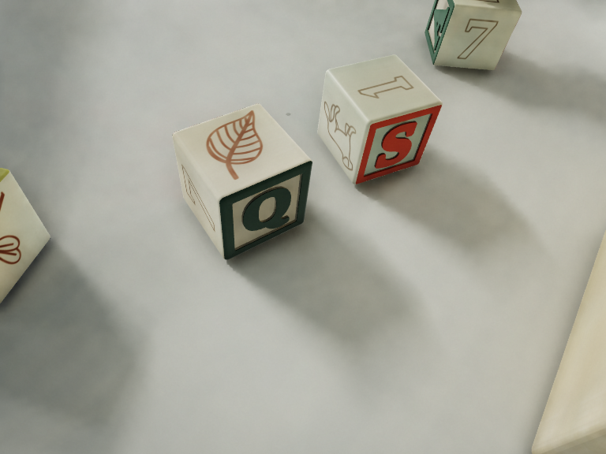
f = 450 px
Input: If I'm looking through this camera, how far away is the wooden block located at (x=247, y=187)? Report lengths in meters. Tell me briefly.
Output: 0.121 m, roughly.
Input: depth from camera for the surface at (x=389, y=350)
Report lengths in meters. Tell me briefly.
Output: Estimated at 0.129 m.
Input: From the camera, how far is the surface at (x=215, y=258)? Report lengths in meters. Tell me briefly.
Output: Around 0.142 m.
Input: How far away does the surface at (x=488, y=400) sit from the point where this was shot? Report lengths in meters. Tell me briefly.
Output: Roughly 0.123 m from the viewpoint.
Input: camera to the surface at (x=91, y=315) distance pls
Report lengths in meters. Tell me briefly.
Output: That's 0.127 m.
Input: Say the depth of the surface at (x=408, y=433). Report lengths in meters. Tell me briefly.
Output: Estimated at 0.116 m.
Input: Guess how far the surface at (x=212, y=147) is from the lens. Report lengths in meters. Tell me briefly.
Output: I'd say 0.129 m.
